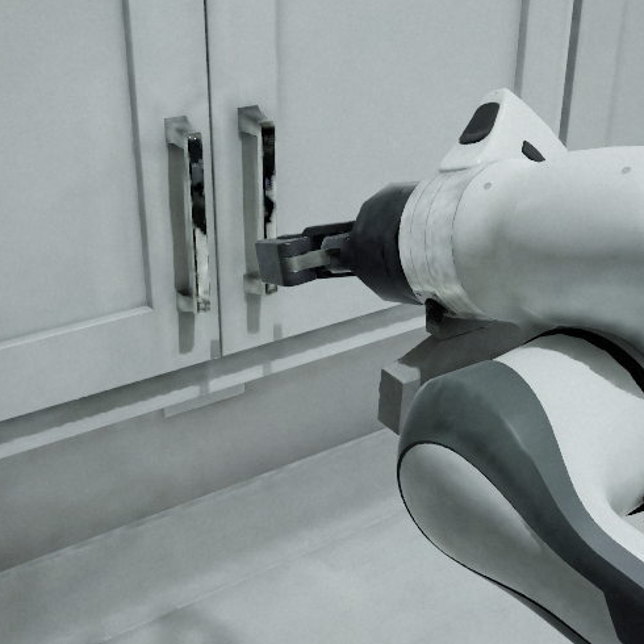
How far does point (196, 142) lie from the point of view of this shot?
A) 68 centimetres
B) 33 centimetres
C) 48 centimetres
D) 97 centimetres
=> A
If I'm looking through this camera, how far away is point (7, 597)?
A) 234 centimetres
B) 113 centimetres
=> B
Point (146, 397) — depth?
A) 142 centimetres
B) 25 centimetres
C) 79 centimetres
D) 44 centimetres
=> C
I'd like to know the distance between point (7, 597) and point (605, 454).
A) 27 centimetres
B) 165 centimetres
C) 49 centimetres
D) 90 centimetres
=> D
